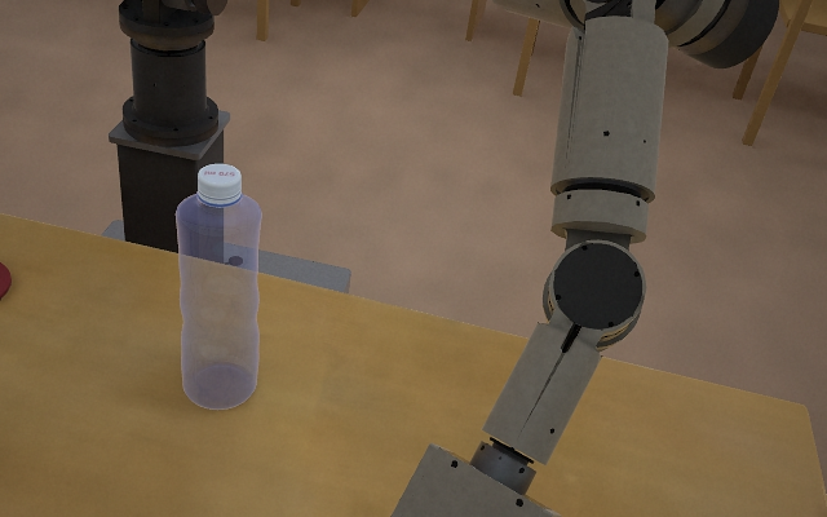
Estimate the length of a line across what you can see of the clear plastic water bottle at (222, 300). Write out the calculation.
Physical span ≈ 6.6 cm
Endpoints: (179, 300), (259, 301)
Span in the image = √((259 - 179)² + (301 - 300)²) = 80 px
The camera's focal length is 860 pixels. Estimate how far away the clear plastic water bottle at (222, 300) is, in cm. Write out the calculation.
Distance = focal length · physical span / span in the image = 860 · 6.6 / 80 = 71.0 cm
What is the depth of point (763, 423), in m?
0.866
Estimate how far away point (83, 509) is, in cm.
68.4
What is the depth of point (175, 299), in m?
0.899
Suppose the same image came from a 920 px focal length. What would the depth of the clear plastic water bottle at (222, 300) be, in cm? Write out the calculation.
Distance = focal length · physical span / span in the image = 920 · 6.6 / 80 = 75.9 cm
